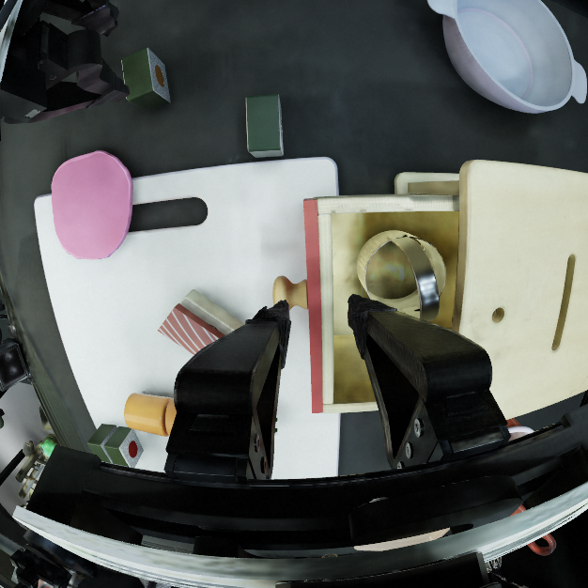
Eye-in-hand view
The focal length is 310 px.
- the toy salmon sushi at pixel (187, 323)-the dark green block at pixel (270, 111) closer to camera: dark green block
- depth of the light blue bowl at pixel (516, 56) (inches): 6.9
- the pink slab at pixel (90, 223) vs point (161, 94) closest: point (161, 94)
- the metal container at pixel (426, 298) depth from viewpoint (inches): 6.3
